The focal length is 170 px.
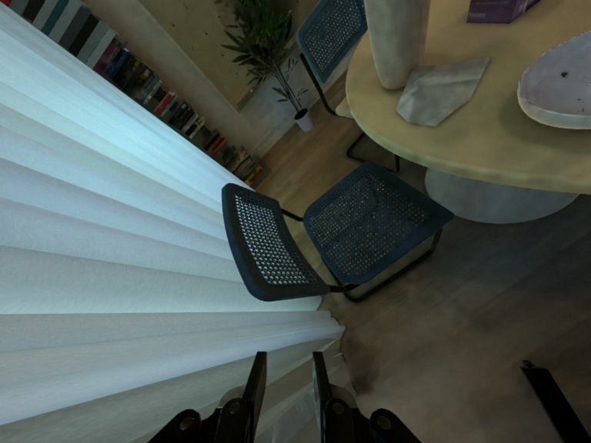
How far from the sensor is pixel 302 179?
1.678m

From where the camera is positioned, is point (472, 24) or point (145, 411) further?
point (472, 24)

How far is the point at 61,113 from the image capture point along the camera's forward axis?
56.4cm

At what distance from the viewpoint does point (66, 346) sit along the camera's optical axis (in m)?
0.232

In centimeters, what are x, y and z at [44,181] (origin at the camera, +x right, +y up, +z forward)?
(-52.5, 8.3, 35.7)

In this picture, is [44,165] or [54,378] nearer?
[54,378]

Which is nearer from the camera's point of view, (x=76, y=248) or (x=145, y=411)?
(x=145, y=411)

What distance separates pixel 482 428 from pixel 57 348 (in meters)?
1.249

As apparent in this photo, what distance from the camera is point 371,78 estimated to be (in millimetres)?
559

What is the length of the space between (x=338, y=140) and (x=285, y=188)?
0.681 metres

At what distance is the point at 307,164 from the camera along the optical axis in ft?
5.663

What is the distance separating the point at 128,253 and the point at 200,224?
302mm

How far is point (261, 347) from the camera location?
459 mm

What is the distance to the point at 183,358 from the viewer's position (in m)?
0.310

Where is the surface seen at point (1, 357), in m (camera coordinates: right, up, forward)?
(-0.331, -0.153, 0.192)

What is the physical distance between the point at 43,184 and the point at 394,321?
4.320 feet

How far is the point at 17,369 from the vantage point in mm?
194
